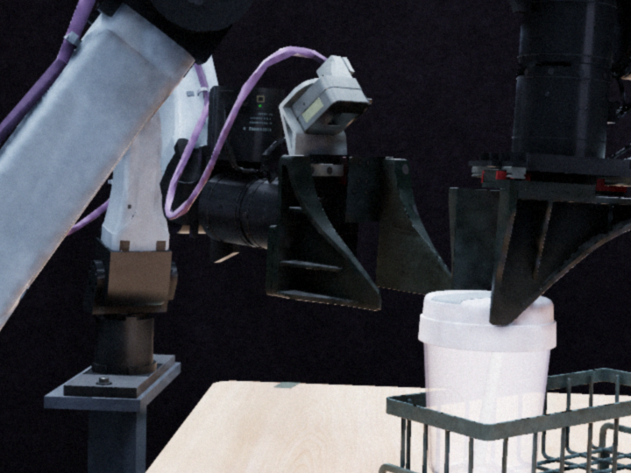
Question: Give me the depth of point (21,192).
Answer: 58cm

Question: Give me the depth of point (629,292).
Answer: 202cm

Question: Give me the depth of point (131,165).
Answer: 113cm

